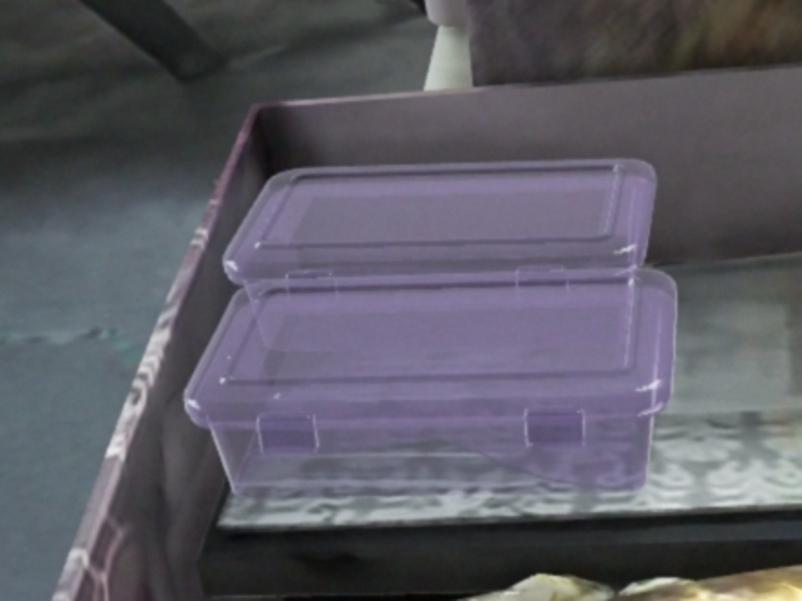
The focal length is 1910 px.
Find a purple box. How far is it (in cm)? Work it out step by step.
Location: (563, 384)
Opposite edges: (186, 387), (673, 380)
Span in pixels = sqrt((673 - 186)^2 + (387 - 380)^2) = 487 px
Real span ≈ 11.2 cm
Distance from the camera = focal length * real span / span in pixels = 1910 * 11.2 / 487 = 43.9 cm
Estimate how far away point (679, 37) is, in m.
0.546
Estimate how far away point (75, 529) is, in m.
1.709
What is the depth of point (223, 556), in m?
0.440
